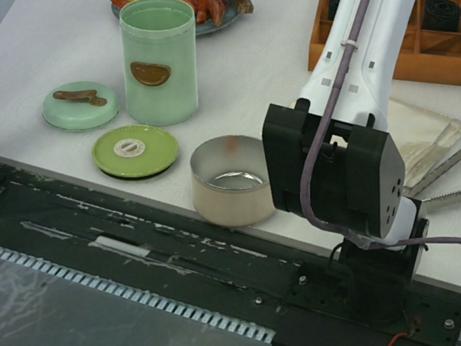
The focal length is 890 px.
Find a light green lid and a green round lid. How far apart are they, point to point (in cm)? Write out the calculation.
Light green lid: pixel (73, 110), depth: about 128.7 cm
Green round lid: pixel (136, 152), depth: about 123.0 cm
Difference in the image plane: about 11.9 cm
Depth difference = 128.7 - 123.0 = 5.7 cm
Straight-line distance = sqrt(difference in the image plane^2 + depth difference^2) = sqrt(11.9^2 + 5.7^2) = 13.2 cm
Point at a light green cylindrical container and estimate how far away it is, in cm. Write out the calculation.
Location: (158, 96)
Edges: (123, 62), (195, 60)
Apparent span = sqrt((195 - 123)^2 + (62 - 60)^2) = 72 px
Physical span: about 10.2 cm
Distance = focal length * physical span / apparent span = 890 * 10.2 / 72 = 126.1 cm
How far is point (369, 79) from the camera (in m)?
0.639
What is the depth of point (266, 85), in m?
1.412
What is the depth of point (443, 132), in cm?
132.2
